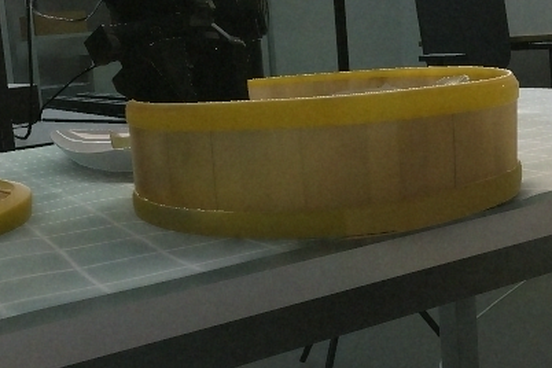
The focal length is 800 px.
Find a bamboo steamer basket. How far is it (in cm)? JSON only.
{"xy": [456, 166], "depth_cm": 43.5}
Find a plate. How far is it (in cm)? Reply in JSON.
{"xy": [99, 155], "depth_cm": 67.7}
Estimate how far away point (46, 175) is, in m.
0.74
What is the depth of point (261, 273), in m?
0.40
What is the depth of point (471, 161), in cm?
44.1
